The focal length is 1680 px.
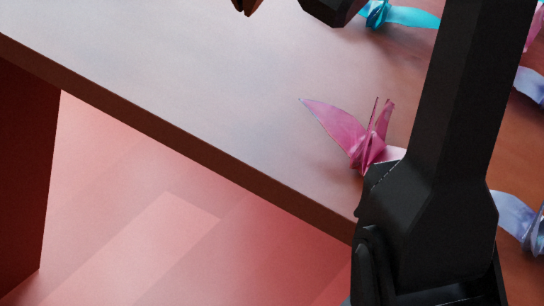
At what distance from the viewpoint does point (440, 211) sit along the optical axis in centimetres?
99.8

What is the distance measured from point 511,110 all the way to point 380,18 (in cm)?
13.7

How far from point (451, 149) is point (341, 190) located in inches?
10.77

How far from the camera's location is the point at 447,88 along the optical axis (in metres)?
0.96

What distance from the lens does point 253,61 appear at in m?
1.35

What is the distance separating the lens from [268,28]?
139.2cm

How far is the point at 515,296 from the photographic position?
1181mm

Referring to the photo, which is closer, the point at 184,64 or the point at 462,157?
the point at 462,157

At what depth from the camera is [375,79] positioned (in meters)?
1.36

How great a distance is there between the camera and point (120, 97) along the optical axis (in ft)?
4.21

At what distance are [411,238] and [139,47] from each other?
1.357ft

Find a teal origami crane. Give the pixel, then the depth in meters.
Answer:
[411,17], 1.415 meters

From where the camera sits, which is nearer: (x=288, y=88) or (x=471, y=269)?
(x=471, y=269)

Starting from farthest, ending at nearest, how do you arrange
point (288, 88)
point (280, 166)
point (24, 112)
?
point (24, 112)
point (288, 88)
point (280, 166)

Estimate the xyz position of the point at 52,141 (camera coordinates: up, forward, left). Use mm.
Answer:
(14, 2022, 265)

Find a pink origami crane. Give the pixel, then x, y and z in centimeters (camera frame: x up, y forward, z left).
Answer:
(360,150), at (0.2, 124.6, -6.6)

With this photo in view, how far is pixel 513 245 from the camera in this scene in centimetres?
122.5

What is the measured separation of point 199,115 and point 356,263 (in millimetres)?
295

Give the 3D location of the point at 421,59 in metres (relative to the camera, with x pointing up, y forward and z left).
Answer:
(0.078, 1.396, -0.125)
